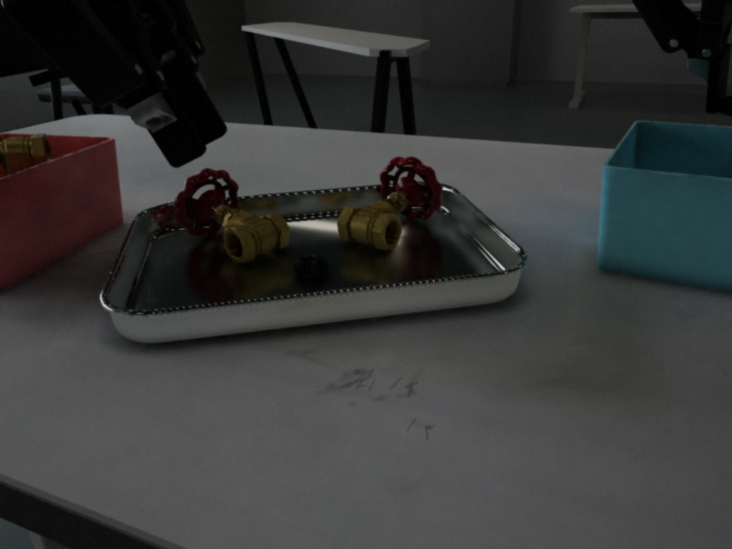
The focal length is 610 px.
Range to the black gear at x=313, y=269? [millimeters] approx. 365 mm
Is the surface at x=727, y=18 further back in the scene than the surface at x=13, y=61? no
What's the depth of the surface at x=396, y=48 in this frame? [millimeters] approx. 1827 mm
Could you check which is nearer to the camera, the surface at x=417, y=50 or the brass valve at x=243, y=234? the brass valve at x=243, y=234
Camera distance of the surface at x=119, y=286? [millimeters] approx. 335 mm
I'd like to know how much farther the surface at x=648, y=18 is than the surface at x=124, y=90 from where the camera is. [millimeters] approx. 77 mm
